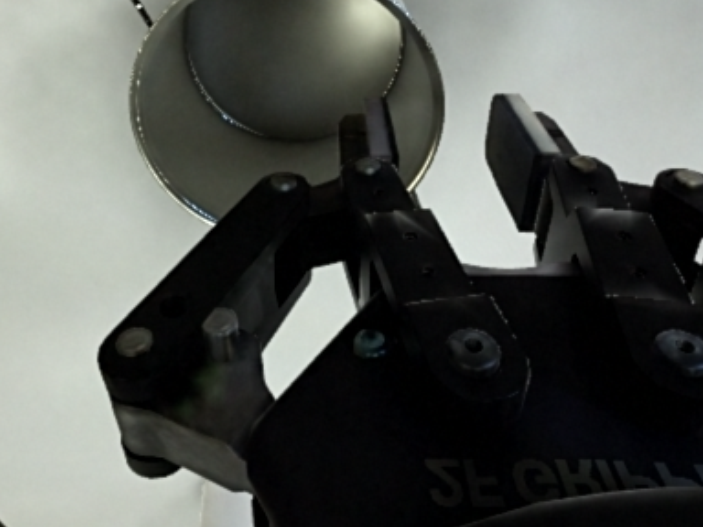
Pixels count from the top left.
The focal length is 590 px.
Depth estimate for the surface at (663,266), please. Roughly is fine. Write numbers in words.
Answer: Ten centimetres.
I'm trying to figure out how much farther back the surface at (136,185) is than the surface at (509,339). Any idea? Roughly is fine. Write numbers in words.
Answer: Eighteen centimetres.
Does the surface at (370,114) appear closer to the camera than the surface at (259,401) in this picture?
Answer: No.
